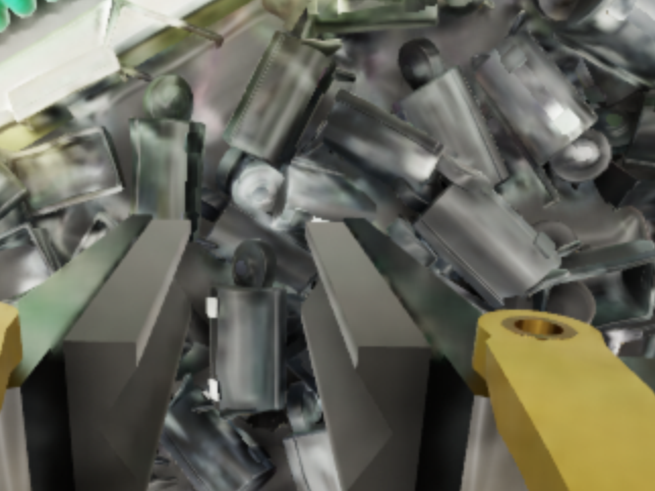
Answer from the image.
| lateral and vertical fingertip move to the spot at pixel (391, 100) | right: 33 millimetres; up: 32 millimetres |
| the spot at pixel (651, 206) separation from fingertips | 95 millimetres |
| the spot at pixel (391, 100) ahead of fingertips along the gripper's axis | 30 millimetres |
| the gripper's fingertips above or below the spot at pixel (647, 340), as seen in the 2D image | above |
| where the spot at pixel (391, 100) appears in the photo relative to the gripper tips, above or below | above |
